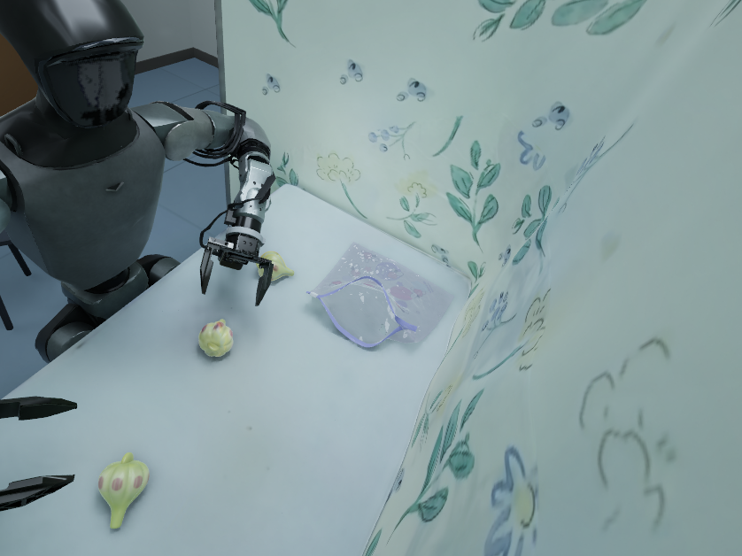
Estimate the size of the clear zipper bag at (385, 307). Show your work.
Real size ≈ 25.2 cm
Opposite edges: (329, 273), (428, 333)
Size in pixels = √((428 − 329)² + (333 − 273)²) = 116 px
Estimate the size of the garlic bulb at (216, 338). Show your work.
Real size ≈ 5.9 cm
Opposite edges: (201, 348), (230, 329)
Size in pixels = √((230 − 201)² + (348 − 329)²) = 35 px
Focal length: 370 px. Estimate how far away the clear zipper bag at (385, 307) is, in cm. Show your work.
Depth = focal length × real size / size in pixels = 370 × 25.2 / 116 = 80.4 cm
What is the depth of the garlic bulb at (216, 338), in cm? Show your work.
Depth = focal length × real size / size in pixels = 370 × 5.9 / 35 = 62.4 cm
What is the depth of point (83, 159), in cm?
45.9
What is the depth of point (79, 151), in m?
0.455
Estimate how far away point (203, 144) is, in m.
0.641
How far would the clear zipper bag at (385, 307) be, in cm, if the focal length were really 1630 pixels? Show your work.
Depth = focal length × real size / size in pixels = 1630 × 25.2 / 116 = 354.1 cm
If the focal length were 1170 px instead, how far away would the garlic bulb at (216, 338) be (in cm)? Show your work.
Depth = focal length × real size / size in pixels = 1170 × 5.9 / 35 = 197.2 cm
